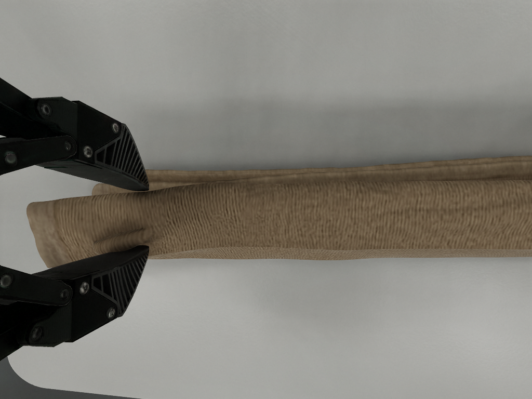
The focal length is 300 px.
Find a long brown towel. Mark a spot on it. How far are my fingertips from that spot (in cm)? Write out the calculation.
Where the fingertips would meet: pixel (142, 218), depth ≈ 19.8 cm
Long brown towel: pixel (251, 227), depth ≈ 19.7 cm
Forward = object depth - fingertip depth = 19.7 - 19.8 = -0.1 cm
Right of the fingertips ≈ 7.2 cm
Down from the fingertips ≈ 0.6 cm
Straight-line distance = sqrt(forward^2 + right^2 + down^2) = sqrt((-0.1)^2 + 7.2^2 + 0.6^2) = 7.2 cm
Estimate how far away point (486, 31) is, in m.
0.213
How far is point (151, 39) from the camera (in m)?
0.230
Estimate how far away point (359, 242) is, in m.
0.192
